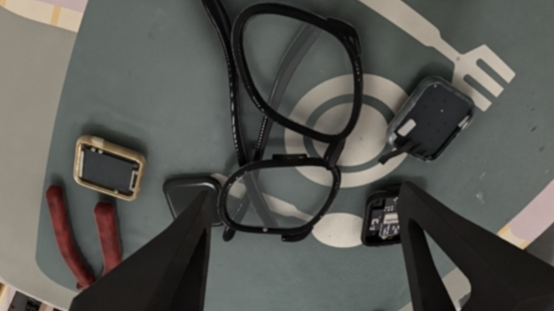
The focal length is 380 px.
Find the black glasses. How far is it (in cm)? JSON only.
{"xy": [295, 47], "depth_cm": 16.1}
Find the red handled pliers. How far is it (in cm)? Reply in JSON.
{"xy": [55, 200], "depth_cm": 21.0}
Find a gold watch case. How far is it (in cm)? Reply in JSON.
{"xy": [95, 171], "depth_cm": 20.2}
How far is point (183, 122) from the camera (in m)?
0.19
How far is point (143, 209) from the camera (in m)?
0.23
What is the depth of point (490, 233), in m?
0.10
